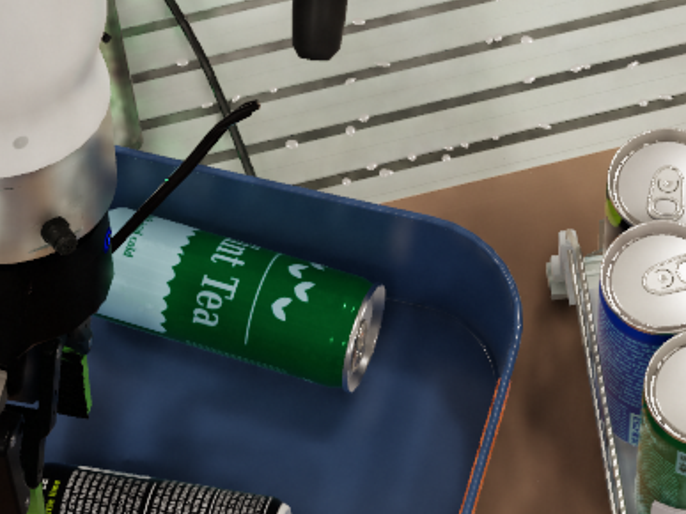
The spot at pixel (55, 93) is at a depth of 1.00 m.
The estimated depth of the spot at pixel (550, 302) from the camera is 1.30 m.
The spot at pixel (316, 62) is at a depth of 1.52 m.
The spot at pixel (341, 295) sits 1.24 m from the camera.
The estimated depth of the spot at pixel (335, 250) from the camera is 1.27 m.
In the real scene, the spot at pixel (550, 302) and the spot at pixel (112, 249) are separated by 0.26 m, point to point.
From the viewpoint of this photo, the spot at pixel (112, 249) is 1.13 m away.
